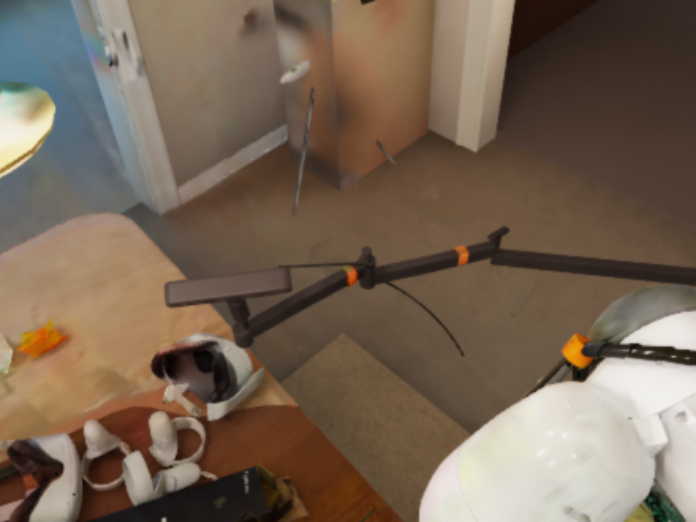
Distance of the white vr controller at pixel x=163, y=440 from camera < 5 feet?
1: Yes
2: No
1
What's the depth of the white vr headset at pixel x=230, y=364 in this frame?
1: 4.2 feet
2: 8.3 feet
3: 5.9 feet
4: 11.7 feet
1
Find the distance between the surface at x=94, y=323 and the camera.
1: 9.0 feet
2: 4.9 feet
2
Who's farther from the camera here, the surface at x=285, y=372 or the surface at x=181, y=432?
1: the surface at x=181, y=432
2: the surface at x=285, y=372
2
